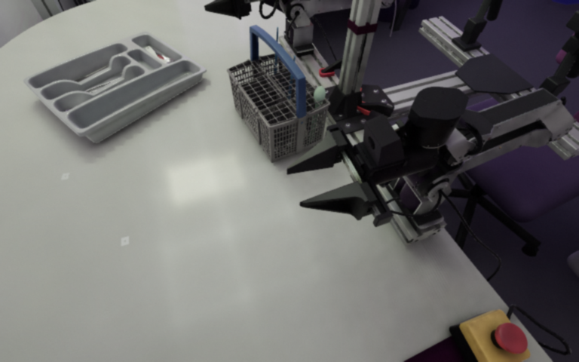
Is the surface at column 546, row 272 or is the grey cutlery basket @ column 264, row 124 the farther one from the camera?
The surface at column 546, row 272

What is the depth value of the grey drawer organizer @ column 128, row 97? Report lengths in centimetres.
Roughly 81.4cm

distance the stop button @ column 509, row 341 and the surface at column 62, row 127
Report lengths in centimetres.
Roughly 99.5cm

From the camera, how far is the stop button @ column 509, row 341? Report lengths in centimetres.
Roughly 43.5cm

Could you tell me how far apart the grey cutlery basket @ column 264, row 124 and the surface at column 353, row 200 really are? Report lengths in centimetres.
Roughly 31.6cm

Taking the surface at column 353, row 200 as the closer one, how much farther is the surface at column 62, row 127? Report lengths in centimetres.
Roughly 37.5cm

Camera distance of the surface at column 401, row 160? Report lengths in centimetres.
Roughly 41.2cm

From the camera, how far is the surface at column 22, row 139? Report lengths in centimetres.
Roughly 75.5cm

